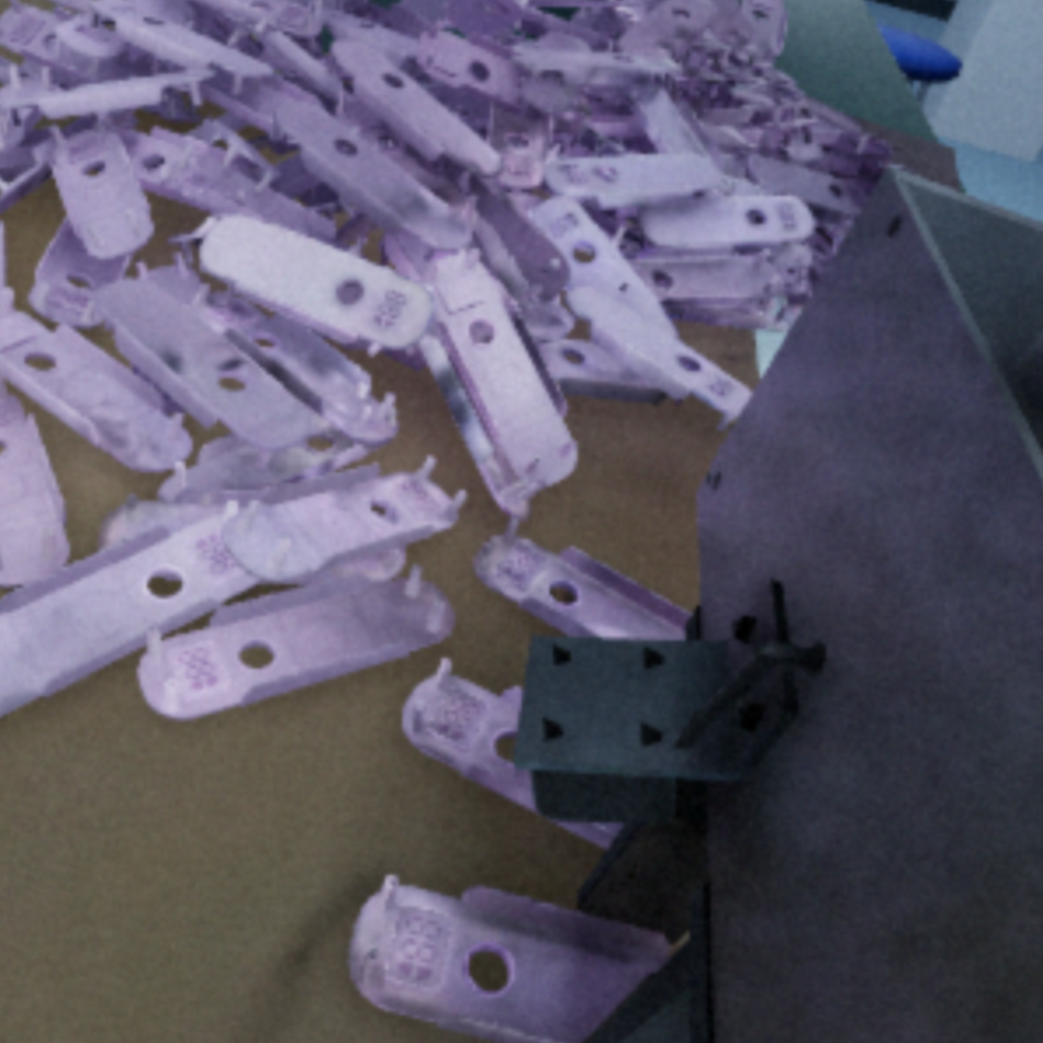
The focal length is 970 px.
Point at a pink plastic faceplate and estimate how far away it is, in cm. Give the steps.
Position in the image: (551, 1002)
Opposite edges: (487, 1038), (524, 896)
Size in the image = sqrt((524 - 487)**2 + (1038 - 896)**2) = 147 px
True size ~ 3.2 cm
Distance from the camera = focal length * true size / size in the image = 970 * 3.2 / 147 = 21.1 cm
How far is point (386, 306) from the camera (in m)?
0.35
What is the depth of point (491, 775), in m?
0.26
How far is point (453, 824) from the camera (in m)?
0.26
